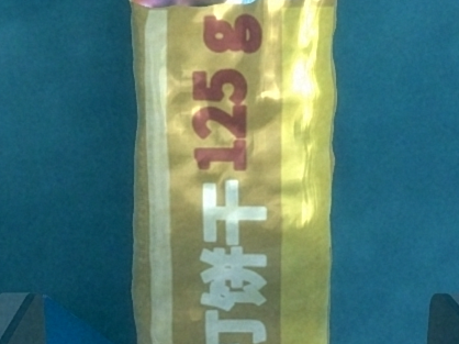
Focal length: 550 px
How far is the yellow cookie pack from my fingertips? -> Something like 0.03m.
pointing at the spot at pixel (x=188, y=147): required horizontal and vertical move -> 0.01m to the left and 0.03m up, roughly.
Give the distance from the end effector fingertips to the spot at pixel (x=146, y=139). -> It's 0.04m.
